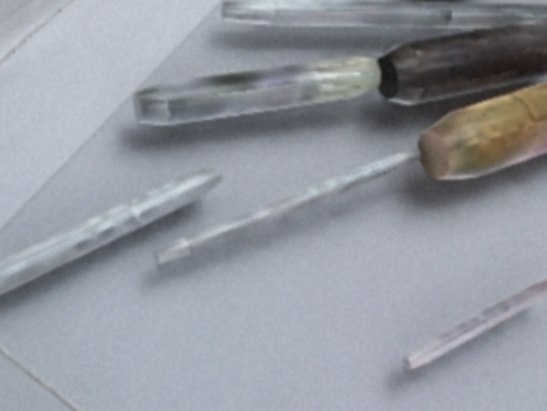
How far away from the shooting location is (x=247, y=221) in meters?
0.185

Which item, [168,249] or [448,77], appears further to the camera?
[448,77]

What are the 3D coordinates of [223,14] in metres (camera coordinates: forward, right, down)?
(0.216, -0.009, -0.034)

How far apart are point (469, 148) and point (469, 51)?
23 mm

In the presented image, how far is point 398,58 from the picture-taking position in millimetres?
205

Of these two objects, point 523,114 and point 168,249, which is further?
point 523,114

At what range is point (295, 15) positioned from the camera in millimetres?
218

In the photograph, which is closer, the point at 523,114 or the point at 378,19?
the point at 523,114

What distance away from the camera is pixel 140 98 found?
0.634 feet

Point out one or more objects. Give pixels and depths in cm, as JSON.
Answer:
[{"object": "long thin rod", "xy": [482, 17], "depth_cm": 22.9}]

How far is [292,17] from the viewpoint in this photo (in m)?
0.218

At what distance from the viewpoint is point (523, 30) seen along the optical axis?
0.217m

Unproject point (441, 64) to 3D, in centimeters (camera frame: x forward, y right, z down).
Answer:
(20.7, 2.9, -2.4)

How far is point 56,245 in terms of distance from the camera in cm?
17.4

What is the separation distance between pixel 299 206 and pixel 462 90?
42 mm

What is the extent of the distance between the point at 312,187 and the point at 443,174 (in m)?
0.023

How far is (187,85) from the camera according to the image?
0.195 m
